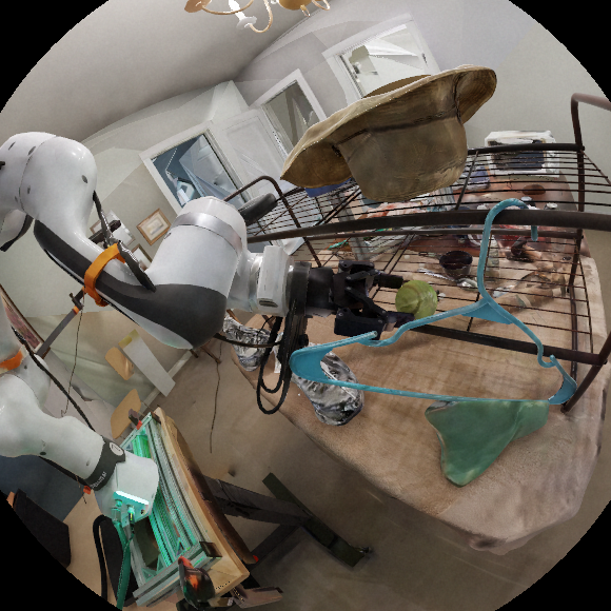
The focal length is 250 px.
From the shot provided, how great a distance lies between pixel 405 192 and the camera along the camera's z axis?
0.236 metres

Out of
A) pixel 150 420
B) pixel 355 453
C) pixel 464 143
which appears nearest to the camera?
pixel 464 143

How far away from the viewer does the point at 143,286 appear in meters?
0.192

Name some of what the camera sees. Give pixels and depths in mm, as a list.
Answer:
- tan hat [394,162]: 210 mm
- blue plastic hanger [307,360]: 285 mm
- dark brown wire rack [426,218]: 211 mm

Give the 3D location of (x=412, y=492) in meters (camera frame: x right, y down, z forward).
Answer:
(0.158, 0.280, 0.274)

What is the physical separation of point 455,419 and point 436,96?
1.170 ft

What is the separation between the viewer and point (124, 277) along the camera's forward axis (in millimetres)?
189

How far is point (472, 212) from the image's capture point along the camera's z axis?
0.175 m

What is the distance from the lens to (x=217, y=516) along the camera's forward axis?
0.378m

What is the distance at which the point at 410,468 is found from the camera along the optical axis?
0.307 m

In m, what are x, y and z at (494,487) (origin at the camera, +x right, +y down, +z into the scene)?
(0.264, 0.258, 0.211)

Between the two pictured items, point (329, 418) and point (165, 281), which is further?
point (329, 418)

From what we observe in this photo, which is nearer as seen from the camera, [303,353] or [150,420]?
[303,353]

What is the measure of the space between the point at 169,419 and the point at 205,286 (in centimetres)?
69.3

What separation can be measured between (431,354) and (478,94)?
45.2 centimetres

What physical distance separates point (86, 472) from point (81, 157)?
1.698 feet

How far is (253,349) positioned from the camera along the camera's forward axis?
25.39 inches

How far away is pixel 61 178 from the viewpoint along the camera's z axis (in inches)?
5.81
